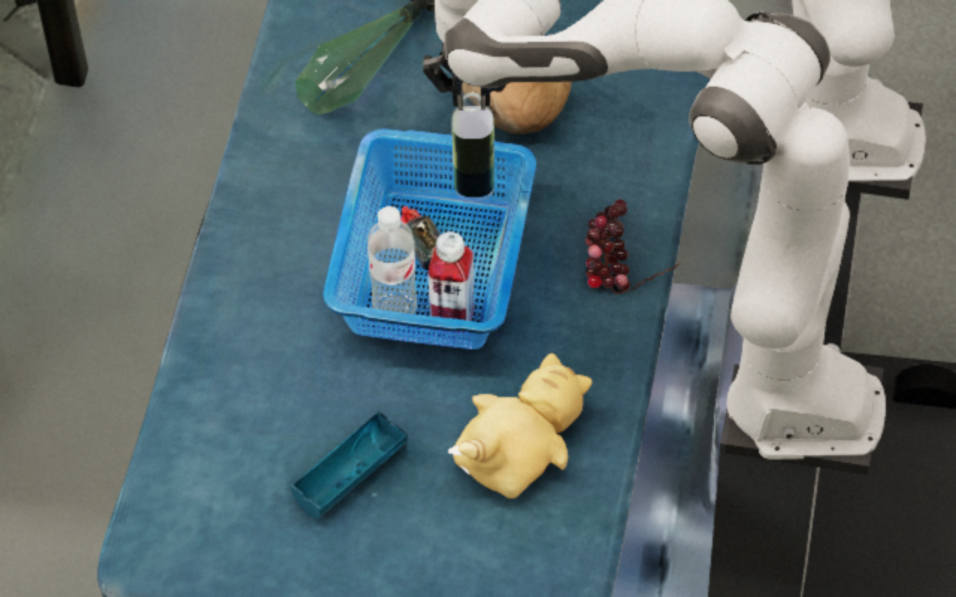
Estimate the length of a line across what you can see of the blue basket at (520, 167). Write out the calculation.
Real size ≈ 32.4 cm
Opposite edges: (407, 341), (448, 134)
Apparent size = √((448 - 407)² + (341 - 134)²) = 211 px
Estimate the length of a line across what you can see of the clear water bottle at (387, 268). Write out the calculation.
Real size ≈ 6.4 cm
Opposite edges: (370, 270), (415, 267)
Apparent size = √((415 - 370)² + (270 - 267)²) = 45 px
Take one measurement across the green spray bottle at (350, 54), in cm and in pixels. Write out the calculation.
Real size ≈ 8.5 cm
Opposite edges: (331, 40), (376, 73)
Apparent size = √((376 - 331)² + (73 - 40)²) = 56 px
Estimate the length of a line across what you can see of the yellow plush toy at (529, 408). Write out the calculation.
Real size ≈ 21.4 cm
Opposite edges: (492, 489), (554, 355)
Apparent size = √((554 - 492)² + (489 - 355)²) = 148 px
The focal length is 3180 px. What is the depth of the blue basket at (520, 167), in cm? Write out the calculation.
Depth = focal length × real size / apparent size = 3180 × 32.4 / 211 = 488.3 cm
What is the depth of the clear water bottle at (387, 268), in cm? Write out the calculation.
Depth = focal length × real size / apparent size = 3180 × 6.4 / 45 = 452.3 cm
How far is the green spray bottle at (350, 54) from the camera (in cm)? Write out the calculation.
Depth = focal length × real size / apparent size = 3180 × 8.5 / 56 = 482.7 cm
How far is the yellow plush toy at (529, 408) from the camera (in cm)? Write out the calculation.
Depth = focal length × real size / apparent size = 3180 × 21.4 / 148 = 459.8 cm
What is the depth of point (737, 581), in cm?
480.2
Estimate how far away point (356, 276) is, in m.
4.66
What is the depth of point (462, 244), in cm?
448.9
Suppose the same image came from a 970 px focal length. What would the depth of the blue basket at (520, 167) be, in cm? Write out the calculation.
Depth = focal length × real size / apparent size = 970 × 32.4 / 211 = 148.9 cm
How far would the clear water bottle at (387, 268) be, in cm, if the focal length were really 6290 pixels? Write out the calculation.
Depth = focal length × real size / apparent size = 6290 × 6.4 / 45 = 894.6 cm
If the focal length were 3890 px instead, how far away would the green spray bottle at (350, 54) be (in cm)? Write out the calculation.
Depth = focal length × real size / apparent size = 3890 × 8.5 / 56 = 590.4 cm
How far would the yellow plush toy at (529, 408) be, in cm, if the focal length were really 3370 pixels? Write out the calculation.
Depth = focal length × real size / apparent size = 3370 × 21.4 / 148 = 487.3 cm
